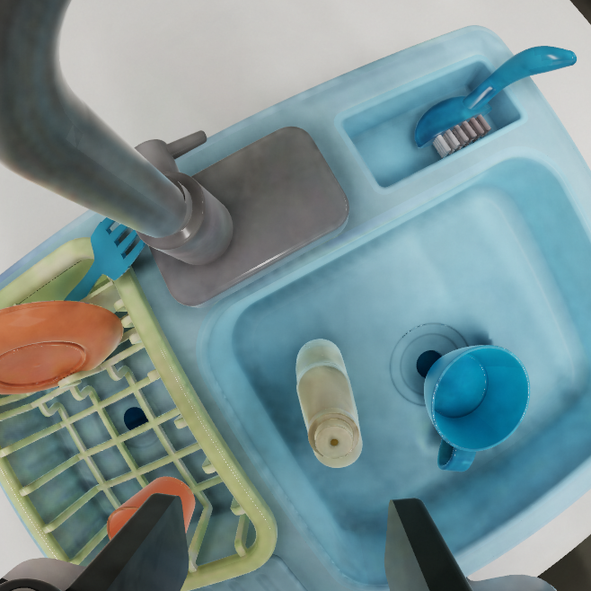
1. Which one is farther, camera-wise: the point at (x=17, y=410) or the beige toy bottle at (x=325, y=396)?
point at (x=17, y=410)
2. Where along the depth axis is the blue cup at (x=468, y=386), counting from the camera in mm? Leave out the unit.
227
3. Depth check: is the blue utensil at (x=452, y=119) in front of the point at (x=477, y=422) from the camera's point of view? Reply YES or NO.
YES
